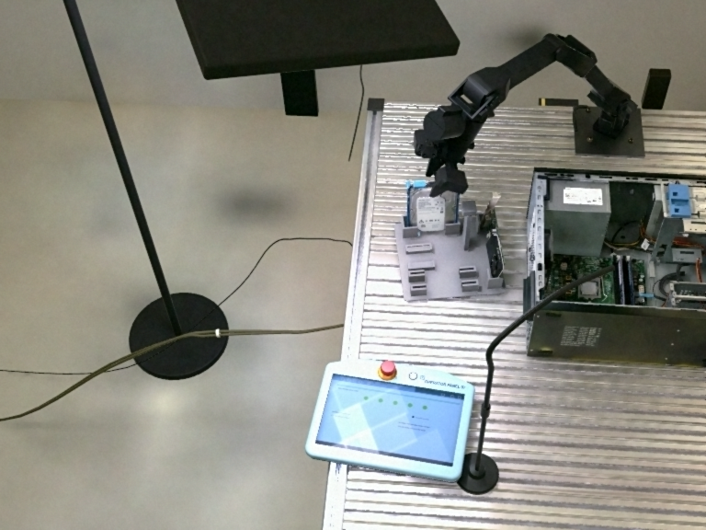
- In the actual world, the graphics card at (488, 218) is how far from the spot at pixel (324, 243), in metres?
- Around 1.13 m, point to point.
- How much distance separates the camera from the grey parts holder tray at (458, 258), in metres?
- That's 2.23 m.
- Say how far the touchscreen control panel at (424, 443) is from the grey parts holder tray at (458, 258). (Unit: metres)
- Best guess: 0.46 m.
- depth from camera for the graphics card at (488, 218)
(Unit: metres)
- Close to 2.22 m.
- What's the distance from my viewpoint to the touchscreen control panel at (424, 443), in metres?
- That's 1.95 m.
